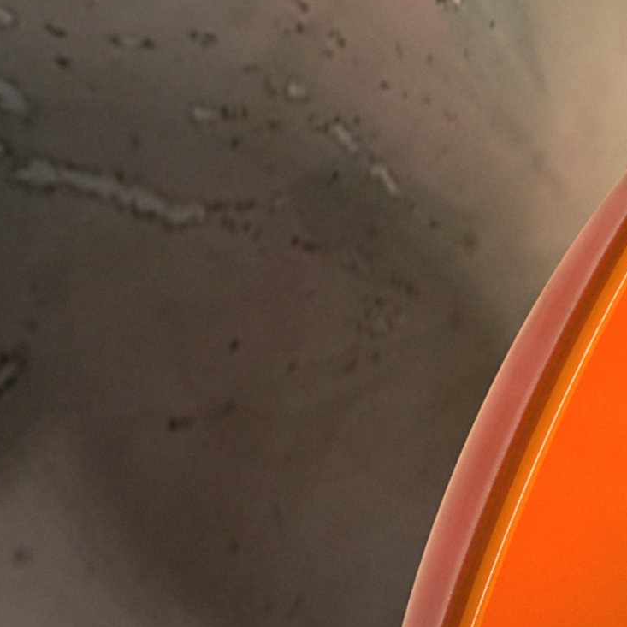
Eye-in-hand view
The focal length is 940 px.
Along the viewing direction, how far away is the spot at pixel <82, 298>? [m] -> 0.153 meters
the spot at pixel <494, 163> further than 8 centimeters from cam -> yes
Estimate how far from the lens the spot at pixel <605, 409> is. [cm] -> 11.5 centimeters
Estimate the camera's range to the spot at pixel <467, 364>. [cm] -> 19.9 centimeters
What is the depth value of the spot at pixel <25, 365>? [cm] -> 14.8 centimeters
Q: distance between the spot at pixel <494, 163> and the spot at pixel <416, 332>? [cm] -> 4.2 centimeters
